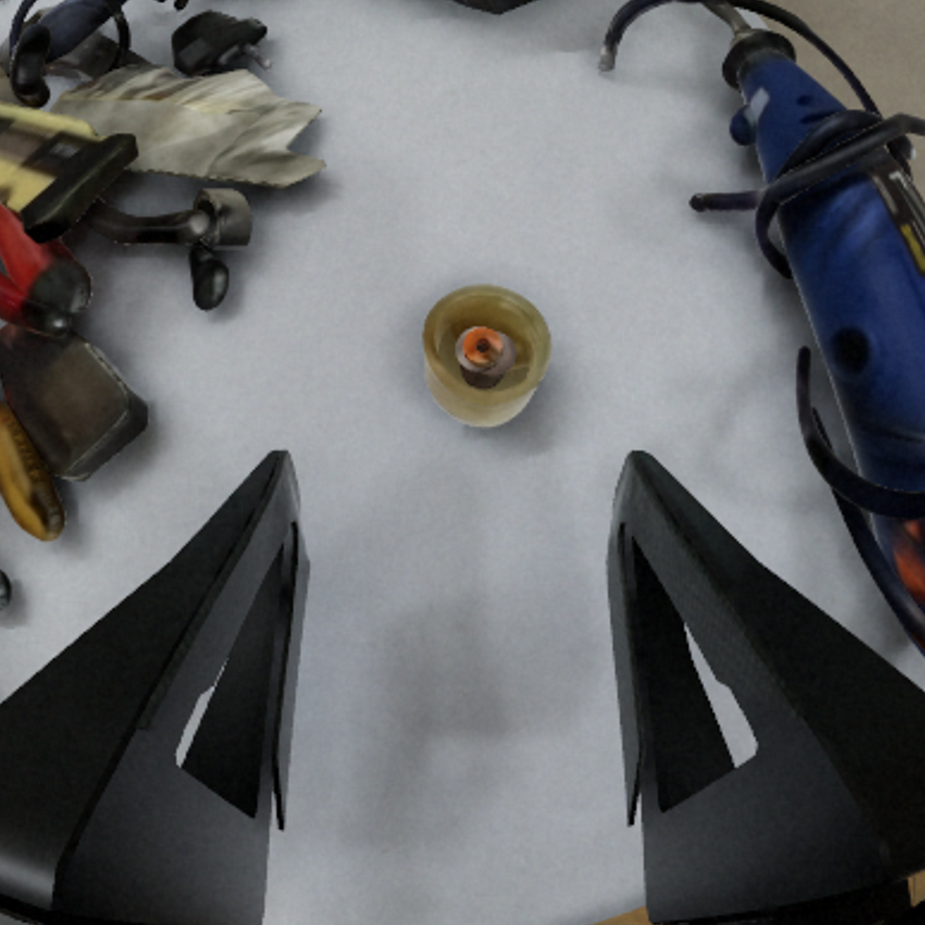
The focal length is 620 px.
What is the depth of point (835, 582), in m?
0.145
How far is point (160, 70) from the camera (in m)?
0.175
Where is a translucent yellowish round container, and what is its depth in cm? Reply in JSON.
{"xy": [442, 346], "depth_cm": 15.5}
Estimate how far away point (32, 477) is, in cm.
13.8
